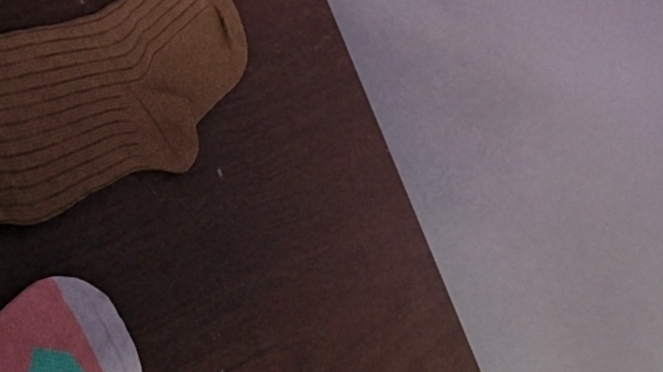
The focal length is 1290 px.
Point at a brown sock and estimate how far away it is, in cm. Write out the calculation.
Position in the image: (51, 123)
Edge pixels: (60, 23), (104, 186)
Size in pixels = sqrt((104 - 60)^2 + (186 - 23)^2) = 169 px
Actual size: about 8.1 cm
Depth = focal length * actual size / size in pixels = 1290 * 8.1 / 169 = 61.8 cm
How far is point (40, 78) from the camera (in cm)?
57.3
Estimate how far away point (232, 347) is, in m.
0.65
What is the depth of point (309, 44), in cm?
84.5
